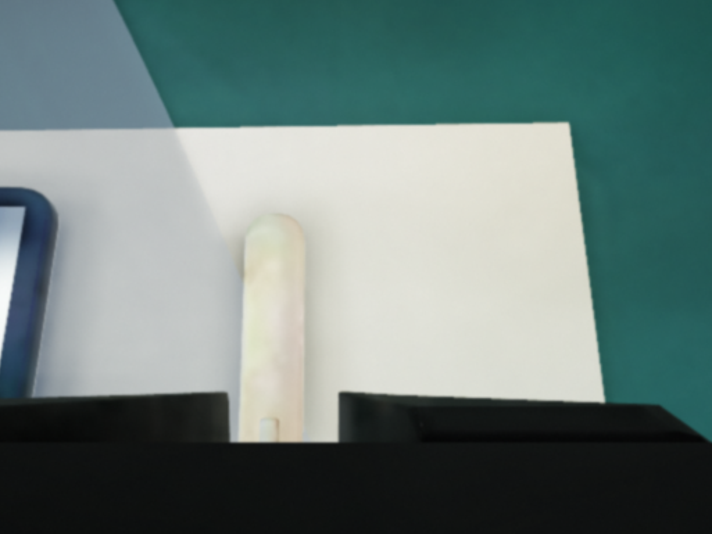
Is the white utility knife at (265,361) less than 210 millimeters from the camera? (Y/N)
Y
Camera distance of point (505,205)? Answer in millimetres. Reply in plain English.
Close to 178 millimeters.
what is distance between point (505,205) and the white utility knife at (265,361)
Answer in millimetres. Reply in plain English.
Best guess: 87 millimeters.
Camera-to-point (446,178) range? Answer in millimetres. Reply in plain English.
Roughly 180 millimeters from the viewpoint.
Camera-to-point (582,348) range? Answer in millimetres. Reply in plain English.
The camera is 168 millimeters from point (582,348).
